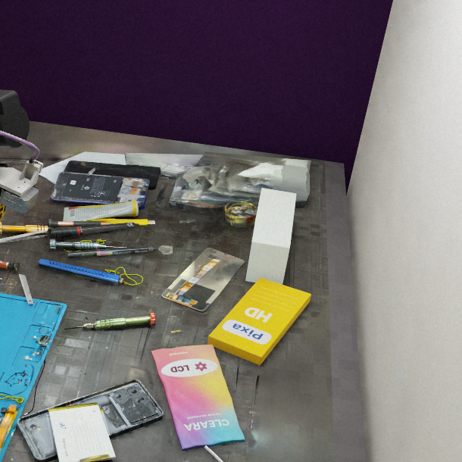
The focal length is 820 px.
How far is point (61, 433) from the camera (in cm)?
100.3
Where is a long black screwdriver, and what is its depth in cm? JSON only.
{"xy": [61, 234], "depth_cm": 135.0}
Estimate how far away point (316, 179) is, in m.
1.60
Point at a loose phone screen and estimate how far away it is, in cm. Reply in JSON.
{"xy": [202, 281], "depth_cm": 129.4}
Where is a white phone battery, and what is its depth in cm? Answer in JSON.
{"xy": [74, 445], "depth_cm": 98.7}
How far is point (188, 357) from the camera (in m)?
1.14
